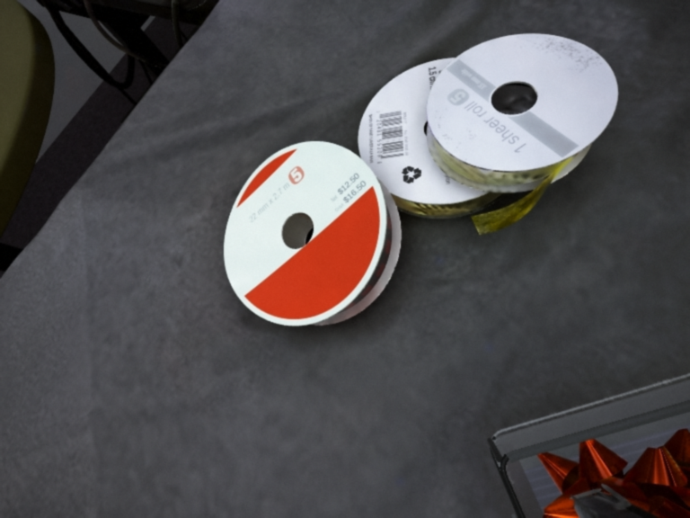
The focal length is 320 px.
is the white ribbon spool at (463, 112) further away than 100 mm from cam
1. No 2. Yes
2
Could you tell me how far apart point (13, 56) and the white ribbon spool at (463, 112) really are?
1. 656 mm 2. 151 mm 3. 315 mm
1
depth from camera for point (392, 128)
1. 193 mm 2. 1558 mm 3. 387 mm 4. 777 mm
1
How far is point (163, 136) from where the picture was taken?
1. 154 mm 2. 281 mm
2
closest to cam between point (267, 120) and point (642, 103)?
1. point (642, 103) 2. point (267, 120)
1
